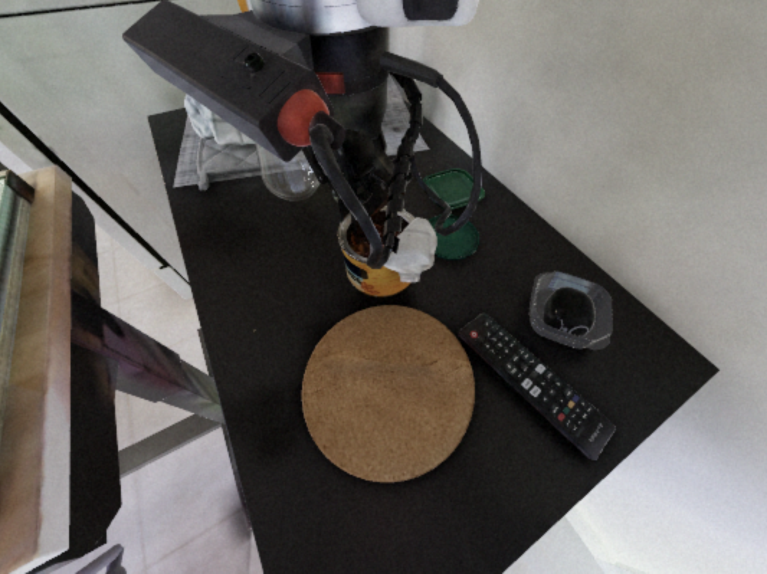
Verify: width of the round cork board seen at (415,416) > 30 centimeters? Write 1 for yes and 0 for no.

0

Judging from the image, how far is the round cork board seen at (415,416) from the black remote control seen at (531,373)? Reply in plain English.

Roughly 13.1 centimeters in a straight line.

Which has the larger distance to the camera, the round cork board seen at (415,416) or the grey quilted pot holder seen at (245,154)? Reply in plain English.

The grey quilted pot holder.

